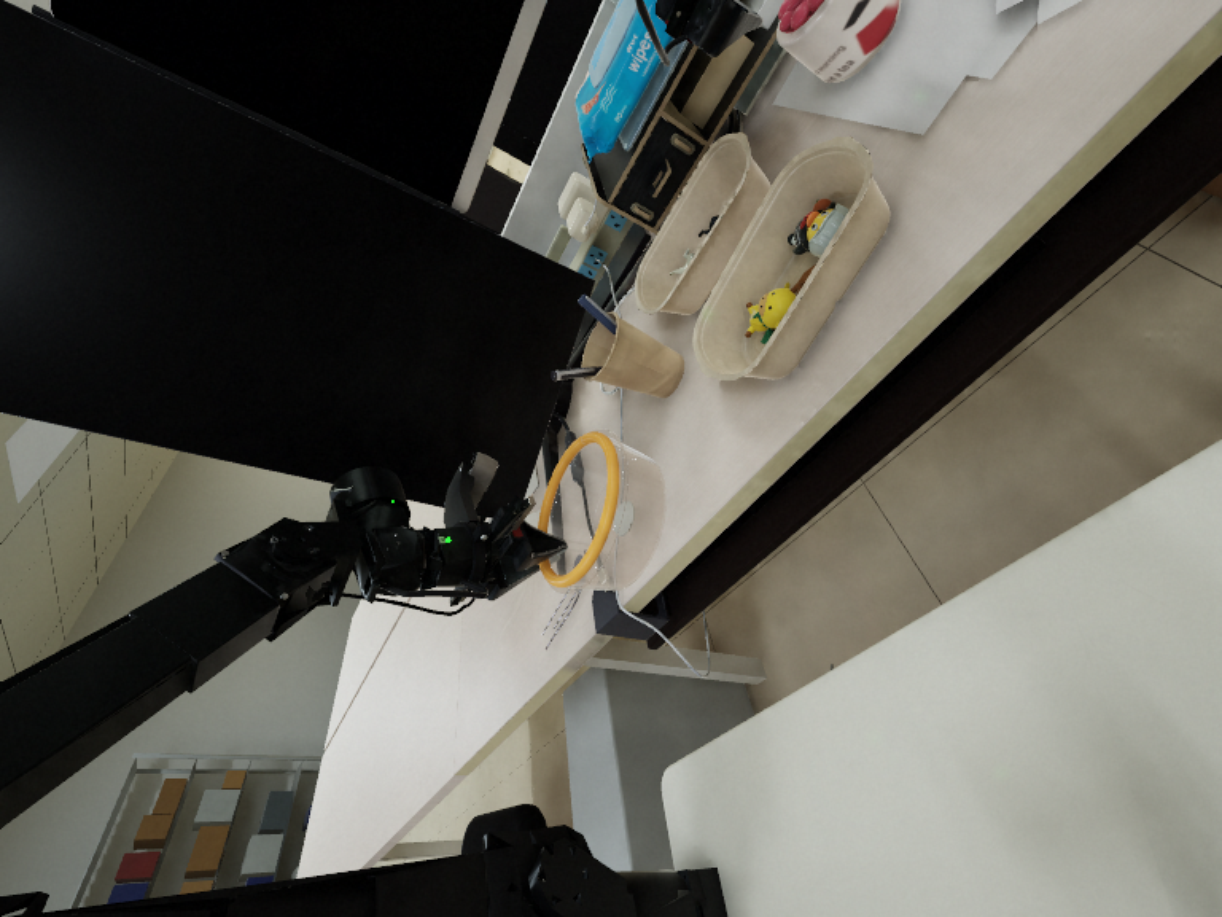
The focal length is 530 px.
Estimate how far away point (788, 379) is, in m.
0.432
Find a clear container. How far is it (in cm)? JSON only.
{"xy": [594, 479], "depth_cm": 59.3}
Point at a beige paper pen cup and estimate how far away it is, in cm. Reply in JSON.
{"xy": [637, 362], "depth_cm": 54.1}
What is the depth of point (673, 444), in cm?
55.3
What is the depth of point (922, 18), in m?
0.409
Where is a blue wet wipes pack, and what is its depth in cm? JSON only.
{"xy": [613, 102], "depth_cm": 56.6}
